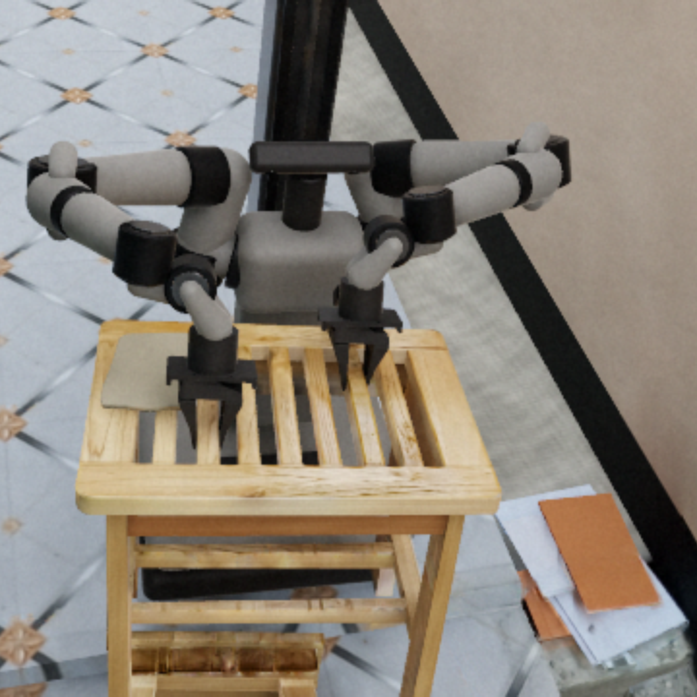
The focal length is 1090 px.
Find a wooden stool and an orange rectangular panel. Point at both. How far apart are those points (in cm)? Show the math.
Wooden stool: at (376, 496), depth: about 120.0 cm
Orange rectangular panel: at (589, 543), depth: about 212.9 cm
Gap in the image plane: about 49.8 cm
Depth gap = 212.9 - 120.0 = 92.9 cm
Distance = sqrt(gap in the image plane^2 + depth gap^2) = sqrt(49.8^2 + 92.9^2) = 105.4 cm
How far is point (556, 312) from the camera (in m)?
2.477
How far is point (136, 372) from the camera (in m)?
1.350
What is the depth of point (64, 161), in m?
1.334
